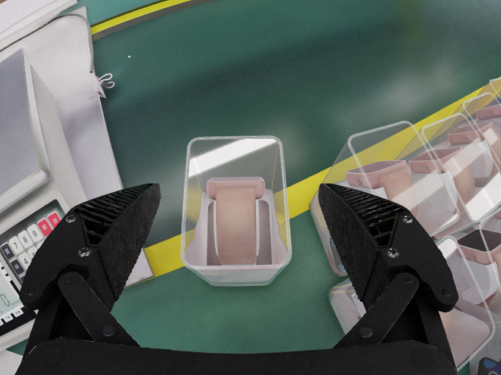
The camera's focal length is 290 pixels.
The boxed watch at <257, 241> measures 6.3 centimeters across.
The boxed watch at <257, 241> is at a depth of 16.0 centimeters.
